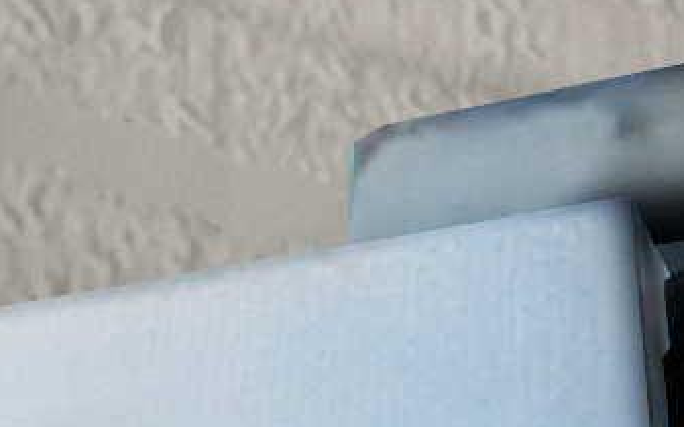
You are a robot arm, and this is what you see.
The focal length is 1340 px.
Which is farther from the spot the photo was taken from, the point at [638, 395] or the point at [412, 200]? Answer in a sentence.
Of the point at [638, 395] and the point at [412, 200], the more remote from the camera is the point at [412, 200].
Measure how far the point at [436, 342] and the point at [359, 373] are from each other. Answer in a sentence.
The point at [436, 342] and the point at [359, 373] sit about 0.6 cm from each other.
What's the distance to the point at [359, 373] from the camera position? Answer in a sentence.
The estimated depth of the point at [359, 373] from the camera is 9.5 cm.
